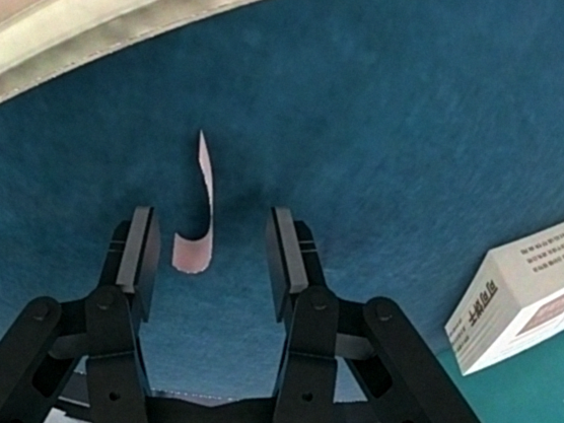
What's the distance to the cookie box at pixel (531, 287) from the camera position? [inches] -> 7.4 inches
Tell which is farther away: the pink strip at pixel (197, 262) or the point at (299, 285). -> The pink strip at pixel (197, 262)
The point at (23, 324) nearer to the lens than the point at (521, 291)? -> Yep
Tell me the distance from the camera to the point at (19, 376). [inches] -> 2.7 inches
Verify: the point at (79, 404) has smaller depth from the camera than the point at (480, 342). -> Nope
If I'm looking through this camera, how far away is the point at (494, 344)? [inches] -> 8.3 inches
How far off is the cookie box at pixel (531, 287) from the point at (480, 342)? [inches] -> 2.3 inches
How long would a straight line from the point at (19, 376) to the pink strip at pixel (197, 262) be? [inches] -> 3.6 inches
